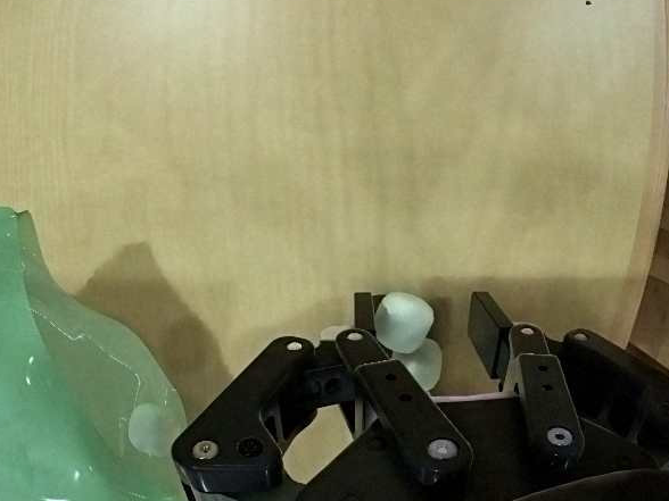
[INFO] depth reading for the marshmallow near (403, 312): 15.9 cm
[INFO] the surface at (467, 448) range from camera: 6.7 cm
[INFO] the crumpled mint-green sheet near (71, 374) depth estimate: 19.8 cm
[INFO] range to the surface at (189, 277): 18.0 cm
[INFO] the surface at (179, 452) range from camera: 7.2 cm
[INFO] front-most of the surface at (354, 432), the surface at (106, 190): the surface at (354, 432)
[INFO] range to the surface at (250, 241): 17.4 cm
[INFO] depth at the surface at (328, 203): 16.9 cm
